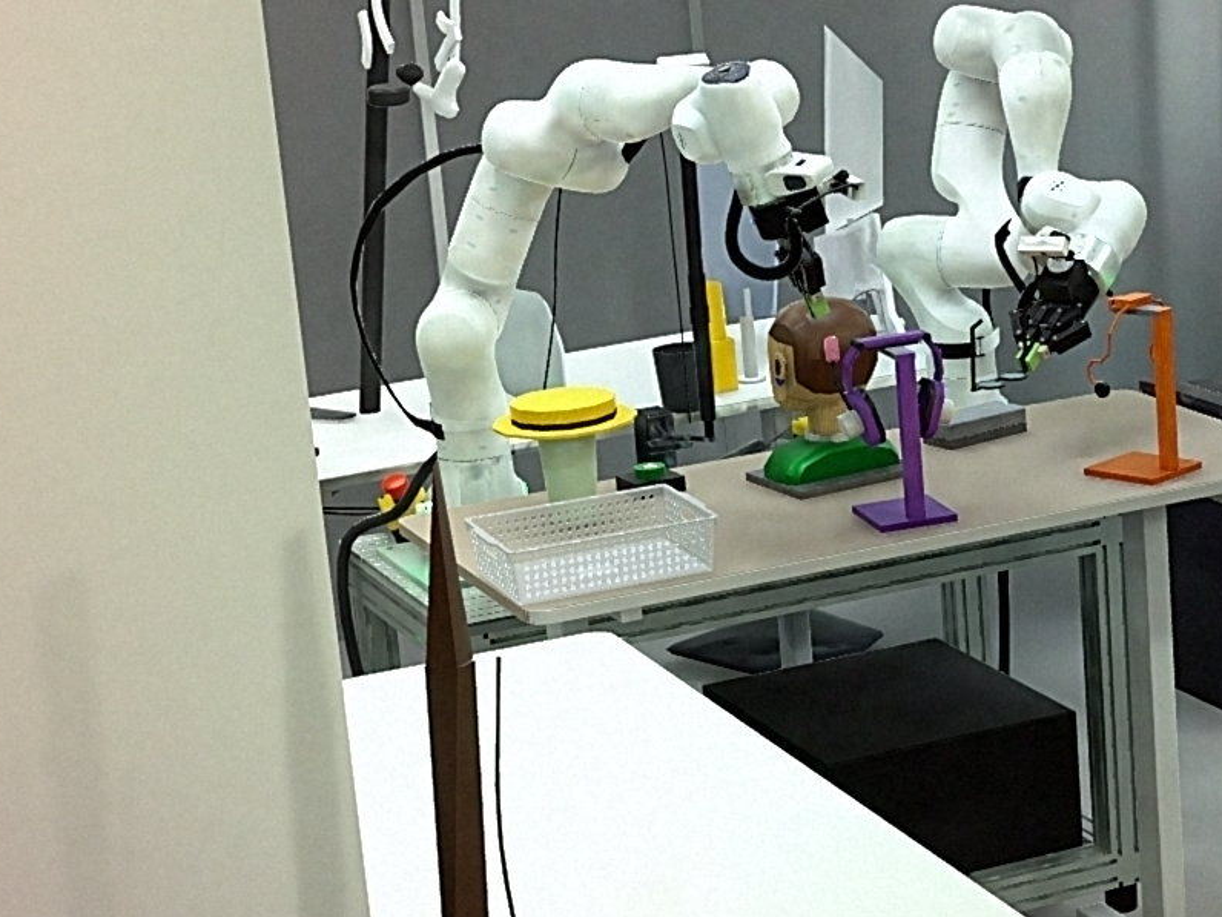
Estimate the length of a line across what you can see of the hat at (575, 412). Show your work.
True span ≈ 18.3 cm
Edges: (503, 416), (632, 409)
Span in the image = √((632 − 503)² + (416 − 409)²) = 129 px
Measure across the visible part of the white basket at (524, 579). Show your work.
True span ≈ 32.7 cm
Edges: (477, 564), (716, 522)
Span in the image = √((716 − 477)² + (564 − 522)²) = 243 px
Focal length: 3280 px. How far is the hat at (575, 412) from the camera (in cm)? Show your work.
Distance = focal length × true span / span in the image = 3280 × 18.3 / 129 = 465.3 cm
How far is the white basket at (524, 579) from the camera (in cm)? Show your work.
Distance = focal length × true span / span in the image = 3280 × 32.7 / 243 = 441.4 cm
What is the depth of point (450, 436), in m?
4.845
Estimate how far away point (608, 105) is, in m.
4.522
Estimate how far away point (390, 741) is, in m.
3.707
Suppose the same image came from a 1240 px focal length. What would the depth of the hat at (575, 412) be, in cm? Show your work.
Distance = focal length × true span / span in the image = 1240 × 18.3 / 129 = 175.9 cm
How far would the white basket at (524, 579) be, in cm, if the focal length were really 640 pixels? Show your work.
Distance = focal length × true span / span in the image = 640 × 32.7 / 243 = 86.1 cm
